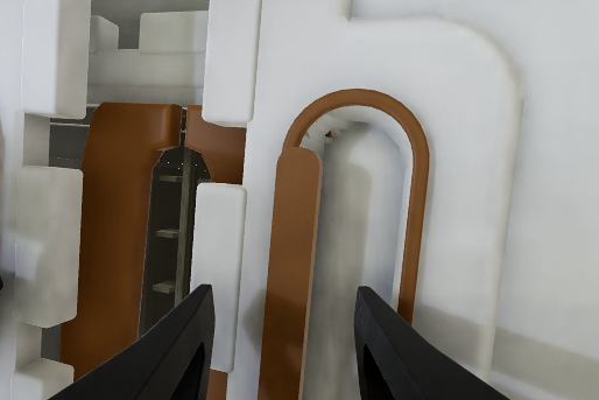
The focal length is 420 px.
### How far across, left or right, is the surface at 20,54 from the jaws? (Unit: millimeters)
left 91

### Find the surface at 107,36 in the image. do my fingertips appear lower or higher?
lower

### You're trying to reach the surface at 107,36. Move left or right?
left

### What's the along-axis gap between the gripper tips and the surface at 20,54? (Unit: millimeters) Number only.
66

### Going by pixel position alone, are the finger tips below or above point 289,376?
above

